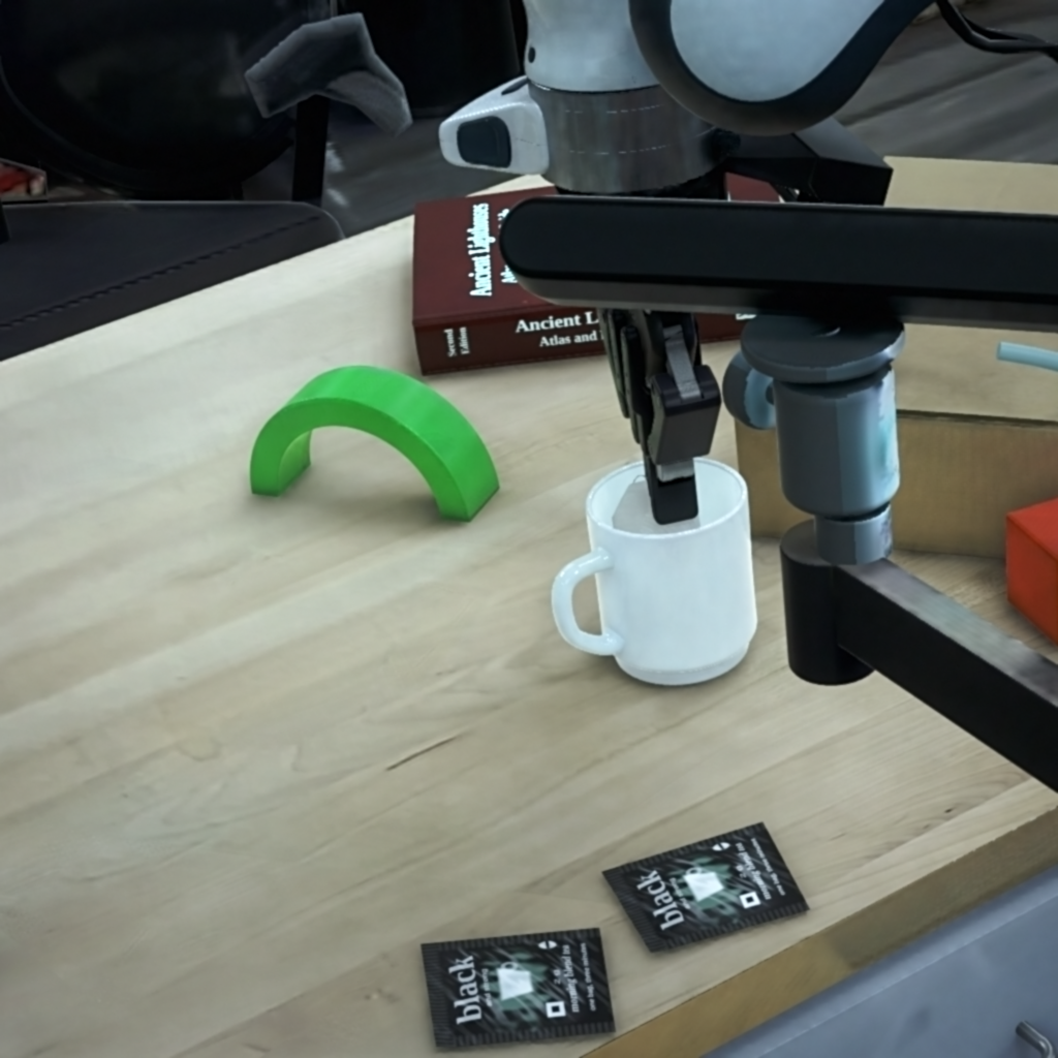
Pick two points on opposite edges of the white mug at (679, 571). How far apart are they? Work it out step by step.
True size ≈ 9.9 cm
Opposite edges: (554, 580), (751, 566)
Size in the image = √((751 - 554)² + (580 - 566)²) = 197 px
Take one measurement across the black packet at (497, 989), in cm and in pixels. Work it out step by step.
True size ≈ 7.5 cm
Opposite edges: (428, 996), (607, 979)
Size in the image = √((607 - 428)² + (996 - 979)²) = 180 px
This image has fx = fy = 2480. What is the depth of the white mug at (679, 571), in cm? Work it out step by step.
Distance from the camera = focal length · true size / size in the image = 2480 · 9.9 / 197 = 124.6 cm
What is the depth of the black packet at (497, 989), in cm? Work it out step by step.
Distance from the camera = focal length · true size / size in the image = 2480 · 7.5 / 180 = 103.3 cm
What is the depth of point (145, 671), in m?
1.29
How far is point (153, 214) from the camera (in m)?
2.82
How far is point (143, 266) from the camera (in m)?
2.69
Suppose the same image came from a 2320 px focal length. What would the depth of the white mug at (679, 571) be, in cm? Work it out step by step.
Distance from the camera = focal length · true size / size in the image = 2320 · 9.9 / 197 = 116.6 cm
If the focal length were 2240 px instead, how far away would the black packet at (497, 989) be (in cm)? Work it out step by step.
Distance from the camera = focal length · true size / size in the image = 2240 · 7.5 / 180 = 93.3 cm
